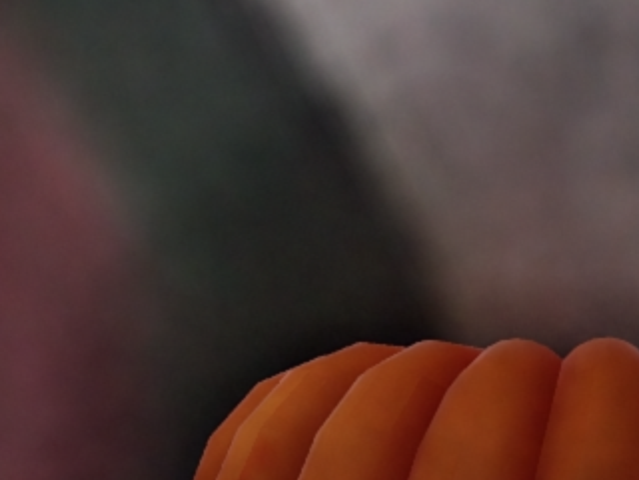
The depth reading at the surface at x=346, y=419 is 2.8 in.
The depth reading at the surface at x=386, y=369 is 2.9 in.
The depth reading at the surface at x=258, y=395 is 3.1 in.
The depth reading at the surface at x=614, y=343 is 2.9 in.
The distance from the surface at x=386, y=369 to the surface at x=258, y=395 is 0.3 in.
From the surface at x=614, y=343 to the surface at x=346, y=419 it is 0.4 in.
